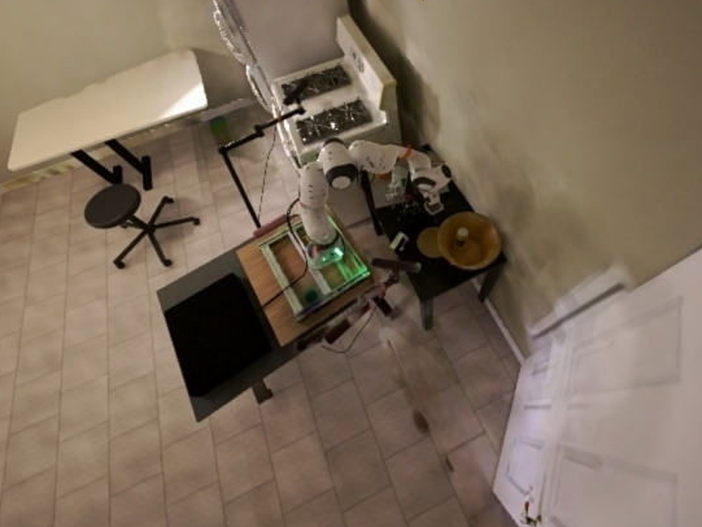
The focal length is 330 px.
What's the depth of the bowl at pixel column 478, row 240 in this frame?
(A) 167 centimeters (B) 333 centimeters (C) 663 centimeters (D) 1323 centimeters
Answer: A
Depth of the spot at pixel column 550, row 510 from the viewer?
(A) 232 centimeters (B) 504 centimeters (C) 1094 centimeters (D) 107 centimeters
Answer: D
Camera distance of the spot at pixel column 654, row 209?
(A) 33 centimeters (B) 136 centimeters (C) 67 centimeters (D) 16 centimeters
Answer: C
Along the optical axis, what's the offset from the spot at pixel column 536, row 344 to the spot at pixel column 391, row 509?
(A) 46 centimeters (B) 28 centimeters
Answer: B
